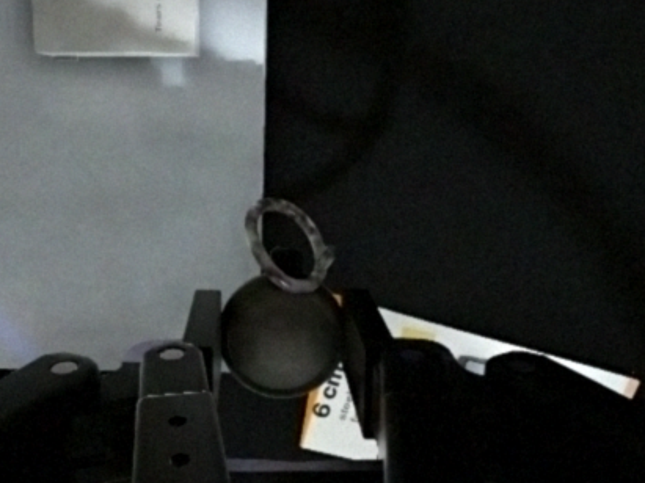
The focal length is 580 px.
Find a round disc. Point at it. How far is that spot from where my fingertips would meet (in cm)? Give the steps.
Where the fingertips would meet: at (281, 325), depth ≈ 15.8 cm
Round disc: at (266, 328), depth ≈ 14.7 cm
Ahead = object depth - fingertip depth = 14.7 - 15.8 = -1.1 cm
Right of the fingertips ≈ -0.4 cm
Down from the fingertips ≈ -0.2 cm
Total distance = sqrt(ahead^2 + right^2 + down^2) = sqrt((-1.1)^2 + (-0.4)^2 + (-0.2)^2) = 1.2 cm
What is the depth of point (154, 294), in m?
0.204
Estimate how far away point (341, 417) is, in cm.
22.7
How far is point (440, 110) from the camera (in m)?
0.209
